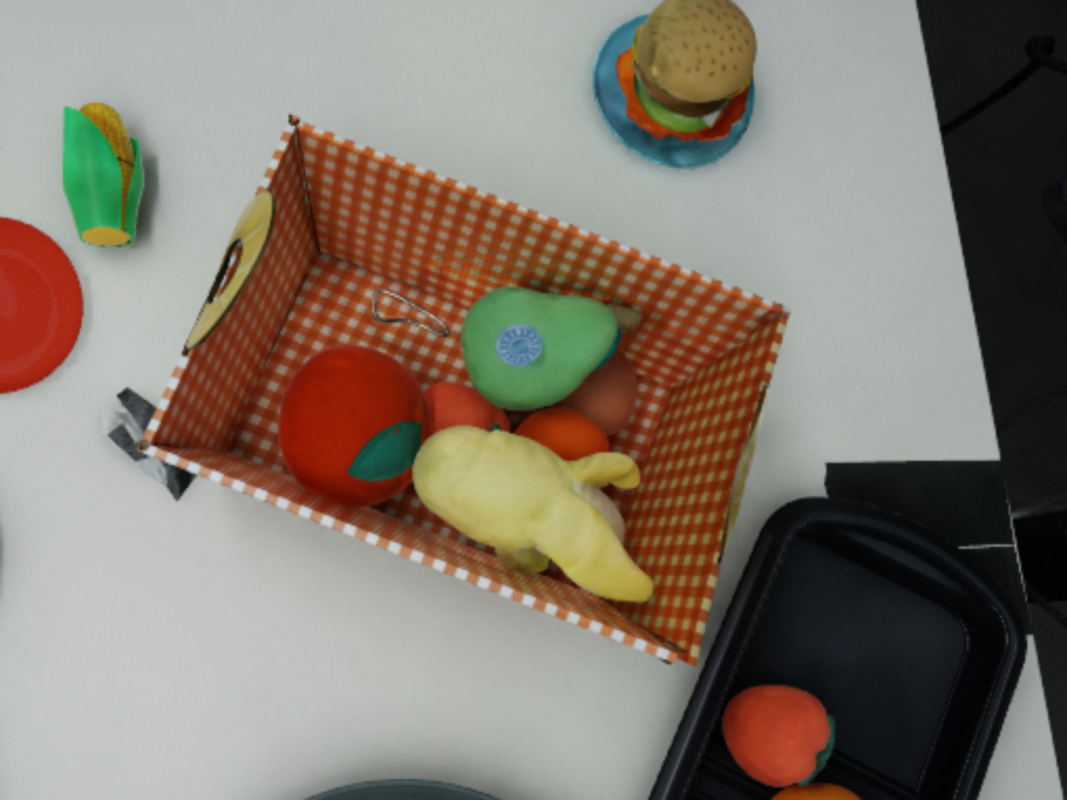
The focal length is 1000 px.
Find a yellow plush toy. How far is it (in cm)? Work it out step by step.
Location: (486, 472)
Opposite edges: (416, 488), (625, 528)
Apparent size = sqrt((625 - 416)**2 + (528 - 488)**2) = 213 px
Real size ~ 10.7 cm
Depth = focal length * real size / apparent size = 1000 * 10.7 / 213 = 50.2 cm
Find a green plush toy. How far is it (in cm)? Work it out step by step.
Location: (498, 342)
Opposite edges: (460, 340), (608, 362)
Apparent size = sqrt((608 - 460)**2 + (362 - 340)**2) = 150 px
Real size ~ 7.6 cm
Depth = focal length * real size / apparent size = 1000 * 7.6 / 150 = 50.7 cm
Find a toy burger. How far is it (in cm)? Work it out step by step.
Location: (691, 86)
Opposite edges: (617, 71), (753, 71)
Apparent size = 753 - 617 = 136 px
Real size ~ 7.9 cm
Depth = focal length * real size / apparent size = 1000 * 7.9 / 136 = 58.1 cm
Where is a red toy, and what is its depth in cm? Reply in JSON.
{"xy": [383, 413], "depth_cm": 46.9}
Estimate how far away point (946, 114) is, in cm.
150.7
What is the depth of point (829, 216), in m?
0.602
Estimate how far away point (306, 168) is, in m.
0.502
